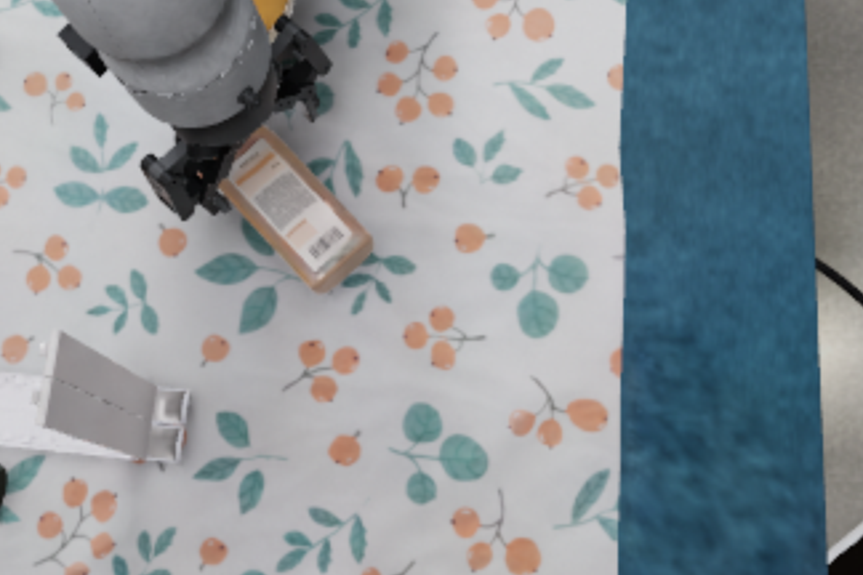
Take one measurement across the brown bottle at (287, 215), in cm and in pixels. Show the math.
Real span ≈ 6.2 cm
Opposite edges: (264, 238), (322, 183)
Apparent span = √((322 − 264)² + (238 − 183)²) = 80 px
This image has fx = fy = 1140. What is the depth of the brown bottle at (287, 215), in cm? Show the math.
Distance from the camera = focal length × real span ÷ apparent span = 1140 × 6.2 ÷ 80 = 88.3 cm
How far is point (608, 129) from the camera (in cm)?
91.2
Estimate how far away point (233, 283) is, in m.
0.916
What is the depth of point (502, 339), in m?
0.886
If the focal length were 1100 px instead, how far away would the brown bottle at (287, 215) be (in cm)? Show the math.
Distance from the camera = focal length × real span ÷ apparent span = 1100 × 6.2 ÷ 80 = 85.2 cm
